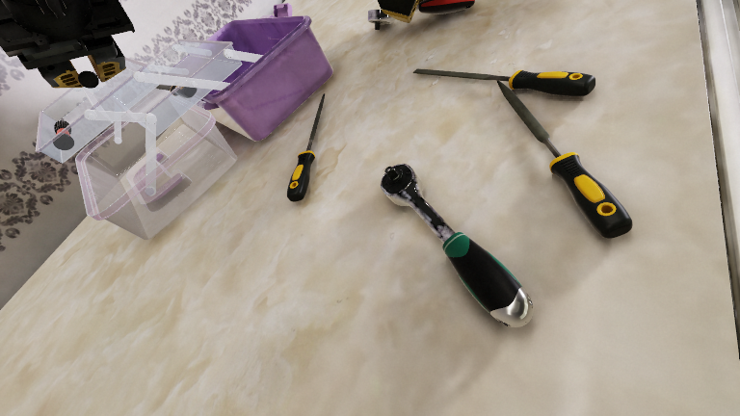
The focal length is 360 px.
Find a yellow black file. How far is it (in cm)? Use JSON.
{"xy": [582, 185], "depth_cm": 20.1}
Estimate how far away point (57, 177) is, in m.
0.553
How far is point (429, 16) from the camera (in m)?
0.453
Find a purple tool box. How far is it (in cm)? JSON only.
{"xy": [240, 81], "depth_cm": 39.1}
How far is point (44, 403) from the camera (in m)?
0.313
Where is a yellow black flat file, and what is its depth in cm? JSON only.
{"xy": [516, 80], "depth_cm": 28.6}
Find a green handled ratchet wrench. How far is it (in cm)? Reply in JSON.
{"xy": [488, 293], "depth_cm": 18.1}
